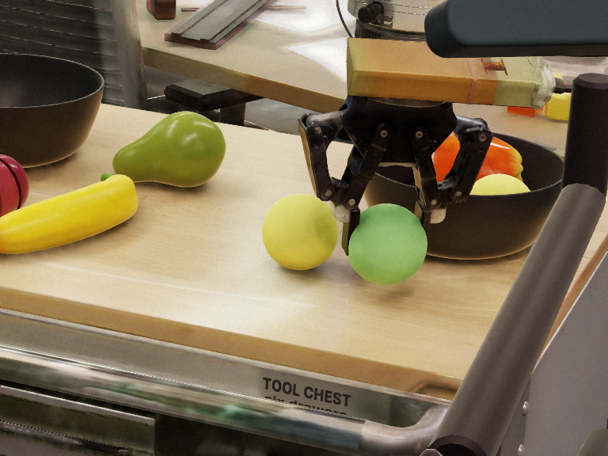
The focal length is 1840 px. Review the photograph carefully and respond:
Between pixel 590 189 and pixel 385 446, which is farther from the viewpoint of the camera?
pixel 385 446

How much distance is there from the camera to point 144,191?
156.5cm

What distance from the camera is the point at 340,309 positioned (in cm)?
134.8

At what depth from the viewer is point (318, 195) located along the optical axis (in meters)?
1.325

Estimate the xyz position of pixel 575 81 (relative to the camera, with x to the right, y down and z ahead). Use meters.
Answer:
(0.149, -0.081, 1.010)

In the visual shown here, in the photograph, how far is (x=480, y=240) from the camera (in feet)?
4.675

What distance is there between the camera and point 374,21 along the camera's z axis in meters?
1.266

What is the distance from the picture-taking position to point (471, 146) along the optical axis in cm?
133.1

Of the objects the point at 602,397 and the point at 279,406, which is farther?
the point at 602,397

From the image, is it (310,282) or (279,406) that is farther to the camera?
(310,282)

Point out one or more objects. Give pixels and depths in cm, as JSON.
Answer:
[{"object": "red radish", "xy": [19, 177], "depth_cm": 146.8}, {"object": "green toy pear", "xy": [195, 140], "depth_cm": 154.8}, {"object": "green ball", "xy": [388, 228], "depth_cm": 133.0}, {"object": "yellow banana", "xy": [75, 209], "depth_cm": 142.5}]

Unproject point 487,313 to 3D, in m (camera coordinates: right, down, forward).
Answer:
(0.135, 0.063, 1.355)

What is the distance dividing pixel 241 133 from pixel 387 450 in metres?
0.583

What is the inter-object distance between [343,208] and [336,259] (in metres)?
0.110

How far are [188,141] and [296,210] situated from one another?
0.632ft

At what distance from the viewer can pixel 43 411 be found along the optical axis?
1.360 meters

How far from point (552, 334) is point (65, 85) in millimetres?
563

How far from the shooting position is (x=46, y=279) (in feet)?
4.507
